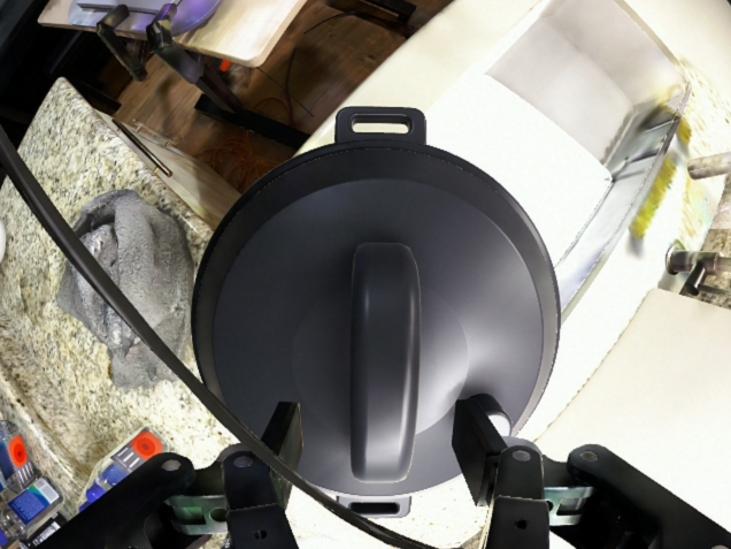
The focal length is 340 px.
Which is farther from the spot the photo was taken from, the clear water bottle located at (44, 487) or the spot at pixel (426, 7)? -> The spot at pixel (426, 7)
Depth comparison between the spot at pixel (378, 167) and the spot at pixel (646, 297): which is farther? -> The spot at pixel (646, 297)
is the spot at pixel (246, 170) further away than 70 in from cam
Reply YES or NO. -> NO
Does the camera see the spot at pixel (293, 108) from a shorter distance than the spot at pixel (4, 216)? Reply YES or NO. -> NO
Could you tell me how far apart the clear water bottle located at (44, 487) and the spot at pixel (293, 108) really are, in inches? No need to be exact. -> ~55 in
Tell me the distance from the viewpoint to the spot at pixel (595, 414). Answer in inches. No need to be exact. -> ~15 in
